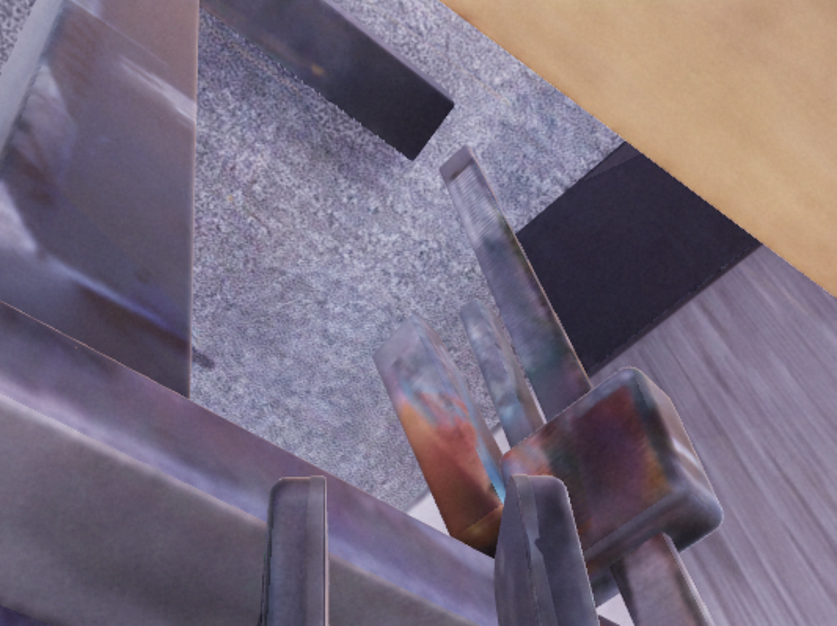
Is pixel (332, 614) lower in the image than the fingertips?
Yes.
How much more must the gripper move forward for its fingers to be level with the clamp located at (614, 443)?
That'd be 108 mm.
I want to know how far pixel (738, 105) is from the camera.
It's 335 mm away.
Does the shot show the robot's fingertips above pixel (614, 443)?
No.
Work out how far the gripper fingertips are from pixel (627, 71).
It measures 238 mm.
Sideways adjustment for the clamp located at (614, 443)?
Close to 65 mm to the right.
